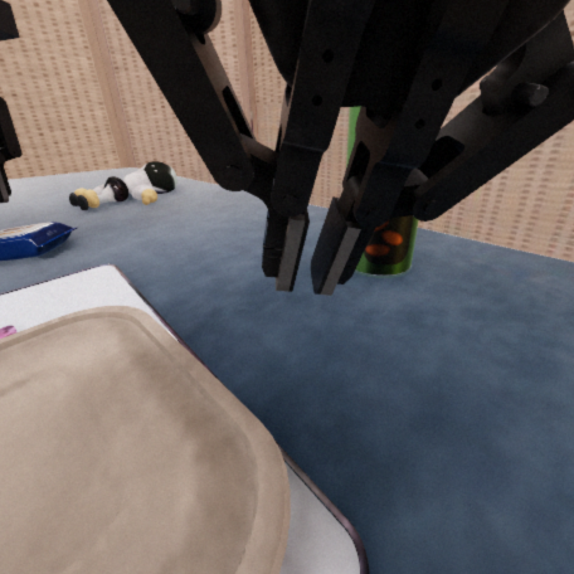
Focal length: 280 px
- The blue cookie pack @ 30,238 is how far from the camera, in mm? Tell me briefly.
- Approximately 298 millimeters.
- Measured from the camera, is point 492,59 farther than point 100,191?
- No.
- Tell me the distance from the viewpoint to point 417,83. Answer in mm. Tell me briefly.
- Depth: 57 millimeters.
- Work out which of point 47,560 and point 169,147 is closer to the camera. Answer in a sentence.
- That would be point 47,560.
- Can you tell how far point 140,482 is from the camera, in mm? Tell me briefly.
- Depth: 80 millimeters.
